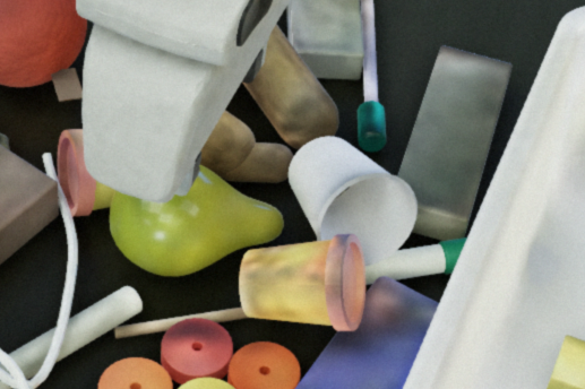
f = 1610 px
How about the yellow-orange tapered container at (x=319, y=283), does it exceed 2 cm across?
Yes.
The yellow-orange tapered container at (x=319, y=283) is how far from the white cup at (x=355, y=189)? In cm, please. Roughly is fine. Just the number.
11
Compute the depth of the yellow-orange tapered container at (x=319, y=283) in camera coordinates. In cm, please. Roughly is fine. Just the number.
79
Tell me how far into the scene the white marker at (x=87, y=325) sits, measured from the camera. In cm, please. Roughly is fine. Just the number.
80
How long is the yellow-orange tapered container at (x=319, y=283) physically? In cm, please. Roughly is fine. Just the number.
7
